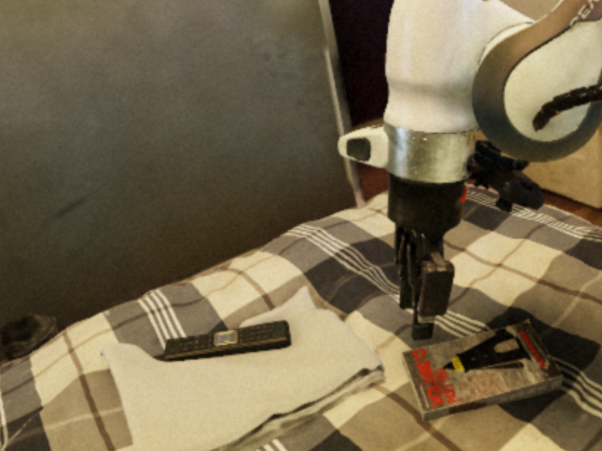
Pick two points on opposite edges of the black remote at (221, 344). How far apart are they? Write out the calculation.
True span ≈ 18.6 cm
Opposite edges: (164, 354), (290, 333)
Apparent span = sqrt((290 - 164)^2 + (354 - 333)^2) = 128 px
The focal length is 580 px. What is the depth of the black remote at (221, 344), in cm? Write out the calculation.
Distance from the camera = focal length * true span / apparent span = 580 * 18.6 / 128 = 84.3 cm
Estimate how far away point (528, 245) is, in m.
0.882
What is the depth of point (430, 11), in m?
0.446
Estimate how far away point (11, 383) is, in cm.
77.5
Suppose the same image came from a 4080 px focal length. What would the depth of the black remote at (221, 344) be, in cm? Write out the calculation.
Distance from the camera = focal length * true span / apparent span = 4080 * 18.6 / 128 = 592.9 cm
